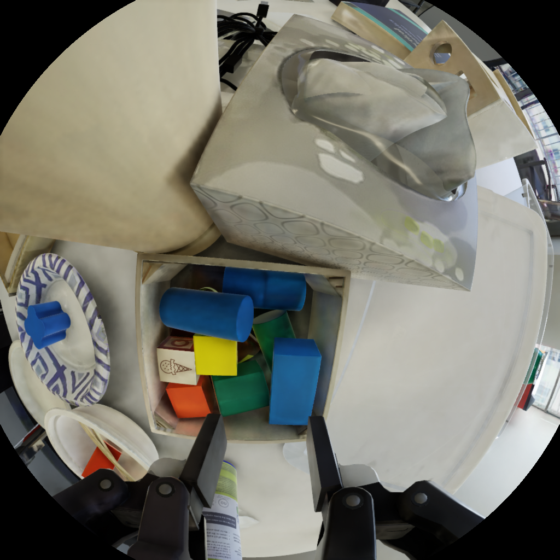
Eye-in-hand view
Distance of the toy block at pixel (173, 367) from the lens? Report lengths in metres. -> 0.13 m
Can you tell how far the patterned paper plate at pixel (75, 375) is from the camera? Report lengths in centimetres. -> 14 cm
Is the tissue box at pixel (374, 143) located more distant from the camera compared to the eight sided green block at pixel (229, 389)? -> no
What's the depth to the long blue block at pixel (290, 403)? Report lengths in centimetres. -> 13 cm
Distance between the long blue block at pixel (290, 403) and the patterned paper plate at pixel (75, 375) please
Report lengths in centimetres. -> 23 cm
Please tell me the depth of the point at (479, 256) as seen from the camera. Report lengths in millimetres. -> 133 mm
